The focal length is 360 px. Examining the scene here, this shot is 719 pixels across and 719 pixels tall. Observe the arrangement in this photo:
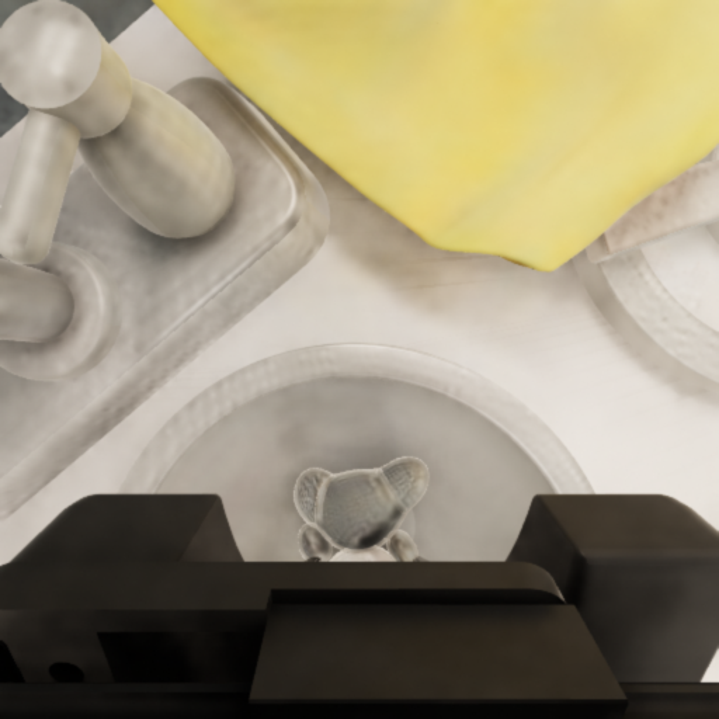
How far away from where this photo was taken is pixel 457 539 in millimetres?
160

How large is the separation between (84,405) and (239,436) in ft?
0.158

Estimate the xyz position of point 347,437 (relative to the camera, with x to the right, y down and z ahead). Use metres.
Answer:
(-0.005, 0.034, 0.161)

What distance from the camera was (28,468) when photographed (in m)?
0.104

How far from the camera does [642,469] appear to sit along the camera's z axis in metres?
0.110

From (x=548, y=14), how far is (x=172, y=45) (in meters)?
0.111

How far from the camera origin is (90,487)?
11.4cm

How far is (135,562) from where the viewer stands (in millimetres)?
37

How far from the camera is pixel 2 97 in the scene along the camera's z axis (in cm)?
11.1

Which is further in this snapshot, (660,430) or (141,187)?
(660,430)

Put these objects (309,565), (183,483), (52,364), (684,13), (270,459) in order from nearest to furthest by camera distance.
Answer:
(309,565), (684,13), (52,364), (183,483), (270,459)

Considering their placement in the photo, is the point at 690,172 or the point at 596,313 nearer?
the point at 690,172

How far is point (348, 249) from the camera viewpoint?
0.113m

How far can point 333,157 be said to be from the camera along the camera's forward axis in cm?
8.7

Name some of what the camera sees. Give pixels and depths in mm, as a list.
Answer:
- tap handle [145,145]: 70 mm

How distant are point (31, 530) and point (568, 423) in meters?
0.170

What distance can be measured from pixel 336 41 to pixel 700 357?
12.5cm

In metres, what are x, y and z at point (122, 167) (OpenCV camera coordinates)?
(-0.046, -0.037, 0.071)
